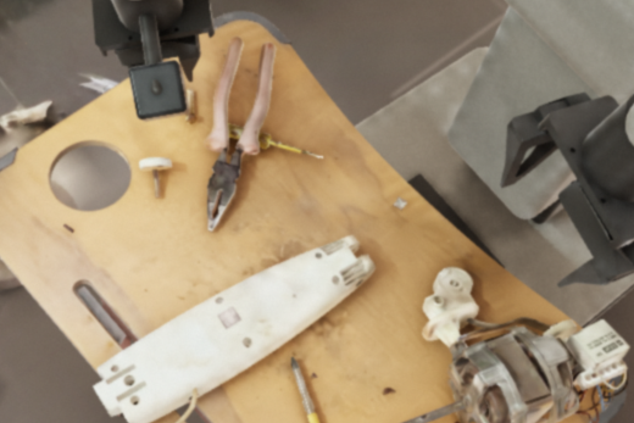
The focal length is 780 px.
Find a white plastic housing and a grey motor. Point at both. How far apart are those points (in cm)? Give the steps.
White plastic housing: at (215, 334), depth ≈ 68.9 cm
Grey motor: at (506, 385), depth ≈ 66.4 cm
Gap across the image ≈ 25.6 cm
Depth gap = 68.9 − 66.4 = 2.5 cm
Straight-line distance = √(gap across the image² + depth gap²) = √(25.6² + 2.5²) = 25.7 cm
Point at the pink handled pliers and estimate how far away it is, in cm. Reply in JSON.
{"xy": [217, 184], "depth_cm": 77.8}
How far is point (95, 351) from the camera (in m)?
0.727
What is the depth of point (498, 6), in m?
1.575
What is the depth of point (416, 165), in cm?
121.2
